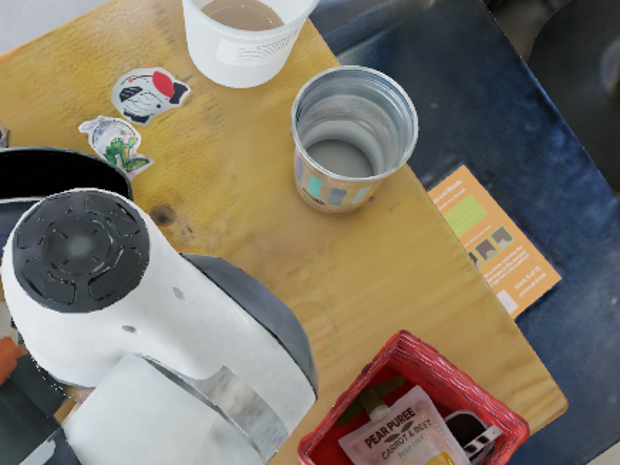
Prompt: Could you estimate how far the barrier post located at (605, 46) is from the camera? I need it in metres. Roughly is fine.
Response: The barrier post located at (605, 46) sits about 2.3 meters away.

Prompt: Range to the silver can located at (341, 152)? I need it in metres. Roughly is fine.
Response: It's about 1.2 meters away.

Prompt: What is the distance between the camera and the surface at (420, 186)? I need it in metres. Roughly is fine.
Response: 1.2 meters from the camera.

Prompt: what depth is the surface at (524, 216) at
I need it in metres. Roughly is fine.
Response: It's roughly 1.8 meters from the lens.

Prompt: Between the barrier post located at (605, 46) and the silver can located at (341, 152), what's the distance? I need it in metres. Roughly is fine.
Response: 1.2 meters or so.

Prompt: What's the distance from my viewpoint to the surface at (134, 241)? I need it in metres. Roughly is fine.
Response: Close to 0.7 meters.

